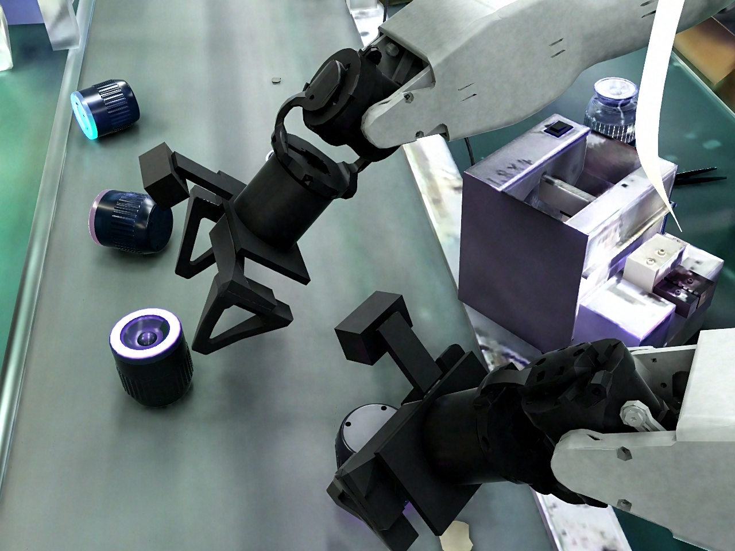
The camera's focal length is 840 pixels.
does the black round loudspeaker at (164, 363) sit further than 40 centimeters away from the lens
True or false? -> true
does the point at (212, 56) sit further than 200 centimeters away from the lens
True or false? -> false
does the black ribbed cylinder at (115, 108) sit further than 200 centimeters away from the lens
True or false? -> false
